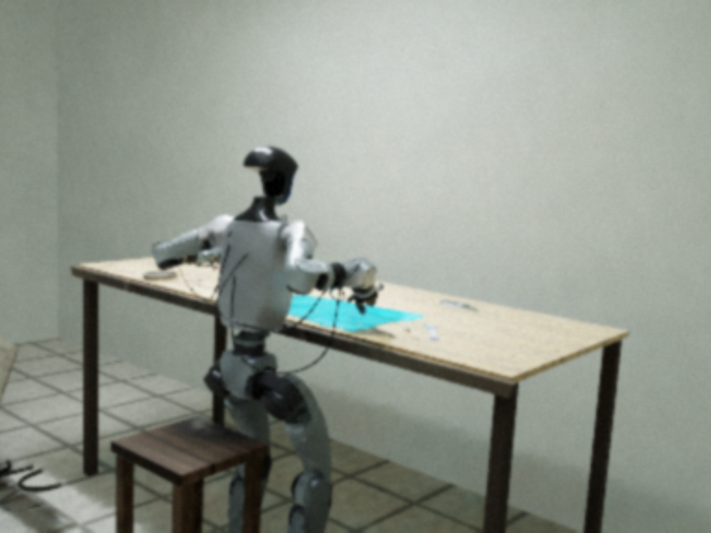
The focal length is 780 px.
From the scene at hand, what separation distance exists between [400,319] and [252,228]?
52.6 cm

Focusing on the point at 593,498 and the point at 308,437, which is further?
the point at 593,498

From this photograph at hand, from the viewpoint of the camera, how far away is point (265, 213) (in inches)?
79.35

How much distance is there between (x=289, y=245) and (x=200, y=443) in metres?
0.621

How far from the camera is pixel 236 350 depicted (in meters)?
1.981

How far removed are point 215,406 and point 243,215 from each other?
1.629 metres

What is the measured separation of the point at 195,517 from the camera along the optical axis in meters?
2.294

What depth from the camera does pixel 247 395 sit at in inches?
80.80

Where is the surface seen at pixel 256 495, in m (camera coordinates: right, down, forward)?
(-0.268, 0.619, 2.122)

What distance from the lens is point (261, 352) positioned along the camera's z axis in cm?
205.9

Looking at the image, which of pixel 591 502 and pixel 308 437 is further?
pixel 591 502

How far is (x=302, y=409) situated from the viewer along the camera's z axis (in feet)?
6.804

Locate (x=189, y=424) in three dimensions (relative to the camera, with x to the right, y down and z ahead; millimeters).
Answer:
(-471, 450, 2231)

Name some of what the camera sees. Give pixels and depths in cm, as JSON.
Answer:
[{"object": "wooden stool", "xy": [197, 450], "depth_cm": 205.1}]

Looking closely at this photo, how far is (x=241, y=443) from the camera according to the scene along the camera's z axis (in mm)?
2114

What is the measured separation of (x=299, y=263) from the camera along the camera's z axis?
1786 mm

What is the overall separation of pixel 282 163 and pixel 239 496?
984 millimetres

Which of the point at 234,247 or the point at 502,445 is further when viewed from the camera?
the point at 234,247
